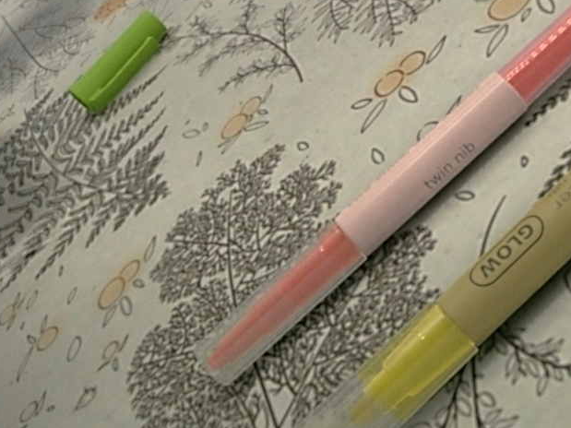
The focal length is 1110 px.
Q1. Check whether the yellow cylinder at (389, 381) lies at a greater depth than the pink cylinder at (296, 288). Reply YES or NO.
A1. NO

Q2. the green pen cap at (112, 71) or point (452, 403) nearer to camera
A2. Point (452, 403)

Q3. How far is point (137, 98) from the yellow cylinder at (389, 381)?
A3. 8.9 inches

Q4. What's the depth of point (228, 424) in this frame?
A4. 9.3 inches

Q5. Determine whether point (65, 219) is positioned at a distance of less than 36 inches from the camera. Reply YES or NO.
A5. YES

